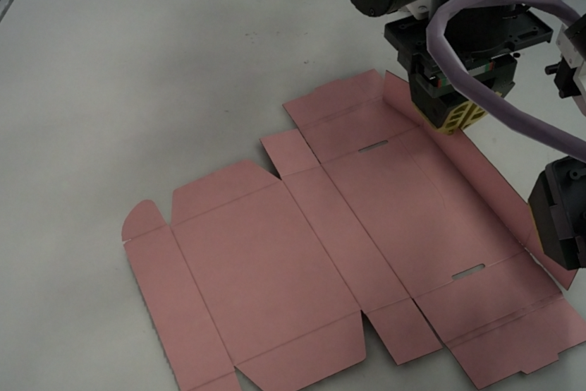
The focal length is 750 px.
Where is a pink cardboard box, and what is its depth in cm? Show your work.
Location: (387, 212)
Edge pixels: (159, 335), (517, 193)
Size in the image = √((517 - 159)² + (335 - 193)²) = 385 px
Physical size ≈ 28.8 cm
Distance from the camera = focal length × physical size / size in the image = 750 × 28.8 / 385 = 56.1 cm
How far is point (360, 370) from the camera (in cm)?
52.1
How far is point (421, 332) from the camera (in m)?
0.53
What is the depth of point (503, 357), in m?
0.51
